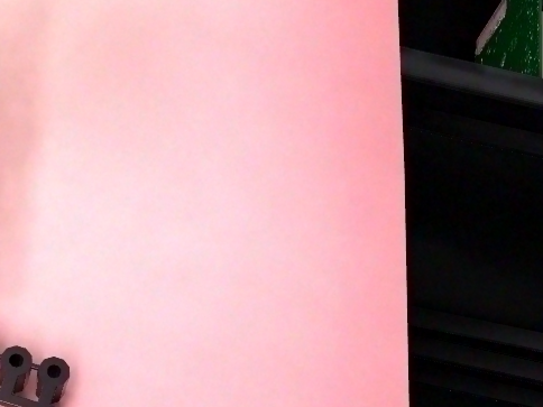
Order the green circuit board at (516, 39) and the spot at pixel (189, 40) by distance to the camera: which is closest? Use a full sentence.
Of the two, the green circuit board at (516, 39) and the spot at pixel (189, 40), the one nearest the camera is the spot at pixel (189, 40).
Give me the depth of the spot at pixel (183, 62). Use a full sentence.
Relative to the camera, the spot at pixel (183, 62) sits at a depth of 0.387 metres.
Check if the spot at pixel (186, 351) is closer to camera than the spot at pixel (319, 27). Write 1 for yes and 0 for no.
1
What's the camera depth reading for the spot at pixel (68, 42)? Use a full sentence.
Relative to the camera, the spot at pixel (68, 42) sits at a depth of 0.381 metres.
